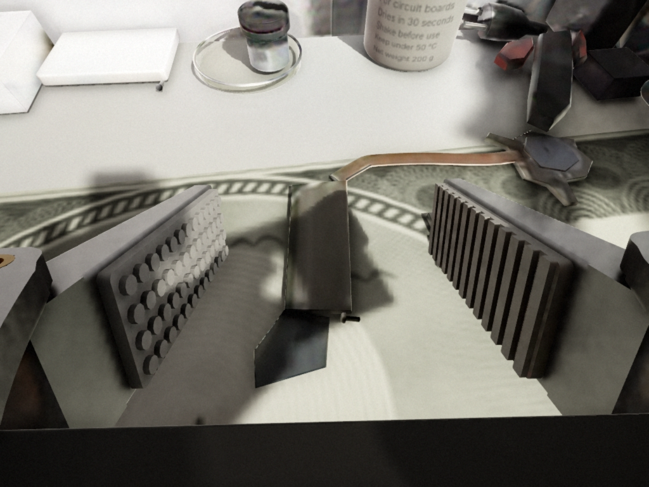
- Can you tell me whether the clear dish at x=219, y=50 or the small capped cylinder at x=271, y=25 is closer to the camera? Tell me briefly.
- The small capped cylinder is nearer.
- Can you tell me whether the flat white box at x=85, y=51 or the surface at x=446, y=434 is closer to the camera? Tell me briefly.
- The surface at x=446, y=434 is nearer.
- Can you tell me whether the surface at x=284, y=33 or the surface at x=243, y=200 is closer to the camera? Tell me briefly.
- The surface at x=243, y=200 is nearer.
- Can you tell me whether the surface at x=130, y=80 or the surface at x=462, y=242 is closer to the camera? Tell me briefly.
- The surface at x=462, y=242 is nearer.
- i need the depth for the surface at x=447, y=343
Tell me briefly.
- 124 mm.
- Checking: how far is the surface at x=417, y=360 from my camera right now? Tell me briefly.
- 120 mm from the camera.
